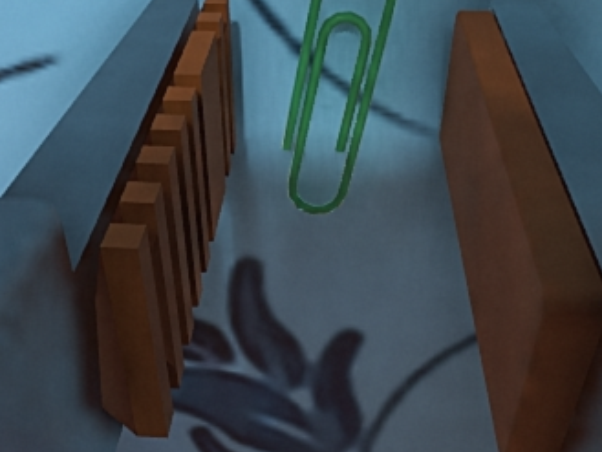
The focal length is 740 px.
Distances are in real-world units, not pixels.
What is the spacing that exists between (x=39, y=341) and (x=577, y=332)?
0.026m

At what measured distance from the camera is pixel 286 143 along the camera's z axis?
0.255ft

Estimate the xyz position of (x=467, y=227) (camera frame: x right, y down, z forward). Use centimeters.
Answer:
(1.3, 0.0, 5.9)

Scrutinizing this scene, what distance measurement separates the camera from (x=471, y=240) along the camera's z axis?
0.057 metres

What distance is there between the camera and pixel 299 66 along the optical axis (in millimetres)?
74

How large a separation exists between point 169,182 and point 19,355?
0.66 inches

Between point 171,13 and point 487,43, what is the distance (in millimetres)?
27

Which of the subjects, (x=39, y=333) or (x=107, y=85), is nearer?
(x=39, y=333)

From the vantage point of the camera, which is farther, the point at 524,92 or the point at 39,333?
the point at 524,92

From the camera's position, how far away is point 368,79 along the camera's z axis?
2.90 inches

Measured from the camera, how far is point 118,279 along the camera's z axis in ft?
0.131

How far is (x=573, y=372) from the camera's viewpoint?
0.040m

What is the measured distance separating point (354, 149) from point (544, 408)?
41 mm

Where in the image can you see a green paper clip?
(383, 28)

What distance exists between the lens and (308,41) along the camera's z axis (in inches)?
2.83

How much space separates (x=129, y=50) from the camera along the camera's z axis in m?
0.058

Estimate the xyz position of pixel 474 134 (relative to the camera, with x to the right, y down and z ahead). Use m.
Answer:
(0.013, -0.007, 0.057)
